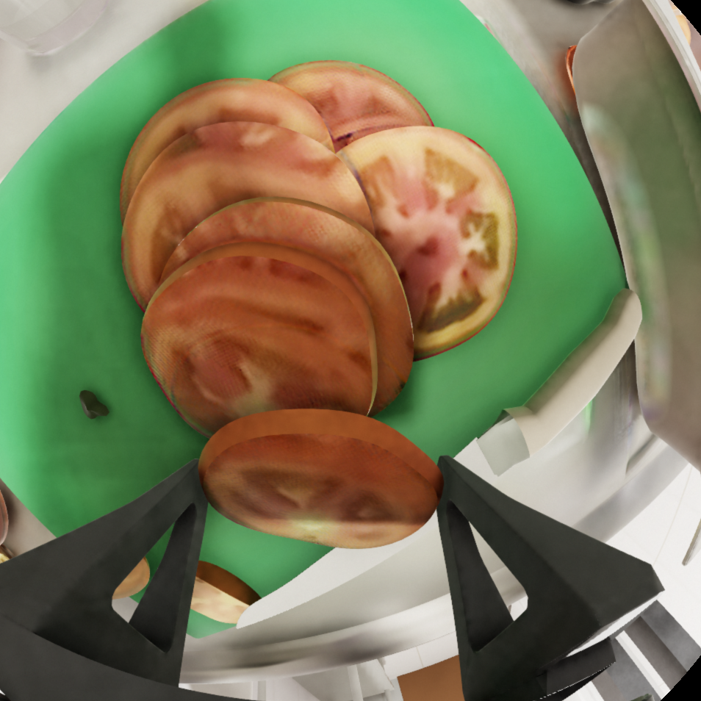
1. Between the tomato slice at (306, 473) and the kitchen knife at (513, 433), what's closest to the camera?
the tomato slice
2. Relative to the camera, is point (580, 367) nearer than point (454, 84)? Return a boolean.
false
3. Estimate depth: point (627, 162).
~11.1 cm
